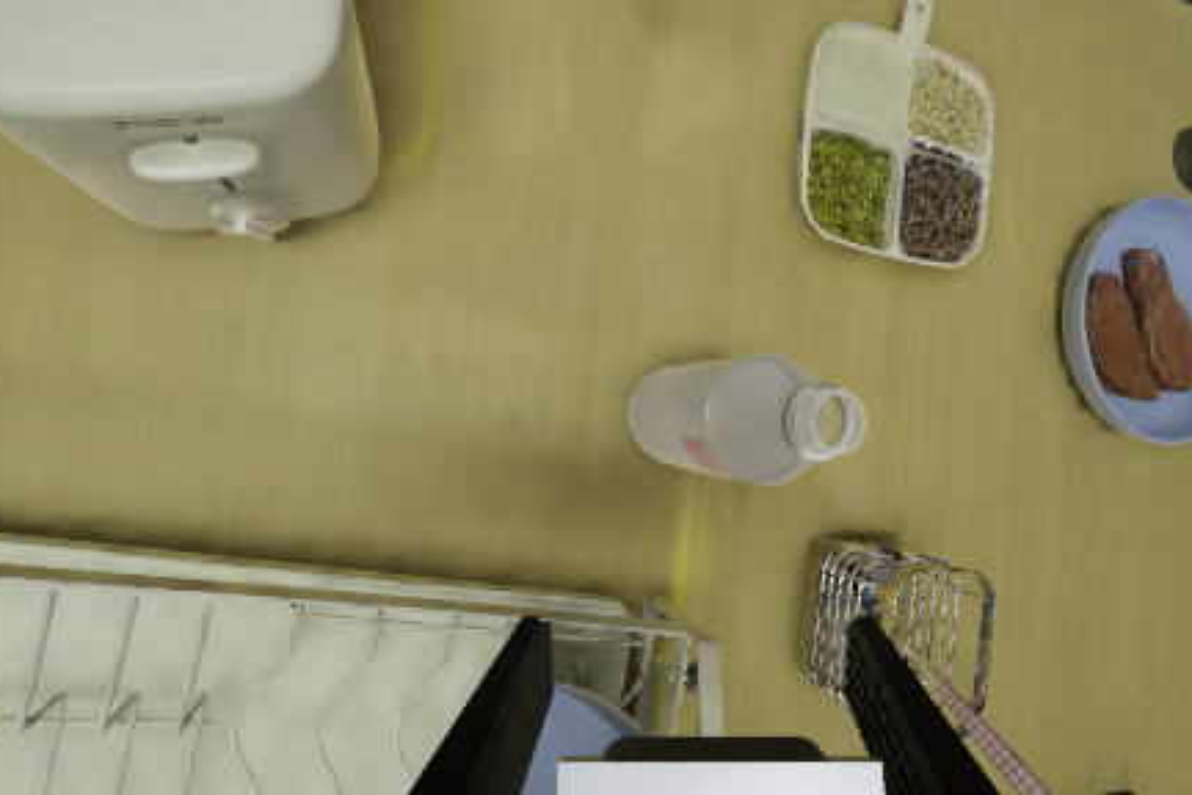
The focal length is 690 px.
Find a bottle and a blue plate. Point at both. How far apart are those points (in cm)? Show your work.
Bottle: at (707, 423), depth ≈ 31.5 cm
Blue plate: at (1149, 222), depth ≈ 60.8 cm
Difference across the image ≈ 43.3 cm
Depth difference = 60.8 - 31.5 = 29.3 cm
Total distance = √(difference across the image² + depth difference²) = √(43.3² + 29.3²) = 52.3 cm
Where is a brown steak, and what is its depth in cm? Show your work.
Pixel: (1163, 313)
Edge pixels: (1141, 248), (1188, 391)
Size in the image = √((1188 - 1141)² + (391 - 248)²) = 151 px
Physical size ≈ 13.5 cm
Distance from the camera = focal length × physical size / size in the image = 690 × 13.5 / 151 = 61.7 cm
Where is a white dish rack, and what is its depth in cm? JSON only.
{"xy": [680, 669], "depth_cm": 36.8}
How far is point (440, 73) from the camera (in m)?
0.405
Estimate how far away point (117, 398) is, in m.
0.349
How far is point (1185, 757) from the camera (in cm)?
63.1
